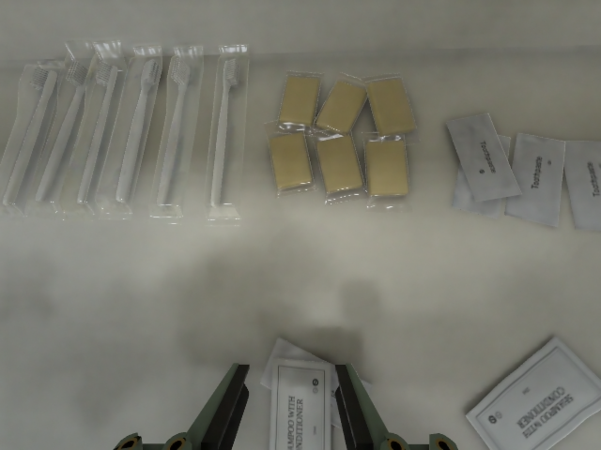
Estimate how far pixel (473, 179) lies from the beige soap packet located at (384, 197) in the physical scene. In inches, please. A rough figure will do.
3in.
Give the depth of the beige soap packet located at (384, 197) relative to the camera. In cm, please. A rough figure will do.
16cm.
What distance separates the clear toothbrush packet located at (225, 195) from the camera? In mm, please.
170mm.
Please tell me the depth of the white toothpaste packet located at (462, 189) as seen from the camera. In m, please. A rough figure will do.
0.17m.
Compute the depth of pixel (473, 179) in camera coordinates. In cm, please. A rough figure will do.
16cm.
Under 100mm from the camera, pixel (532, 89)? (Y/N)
N.
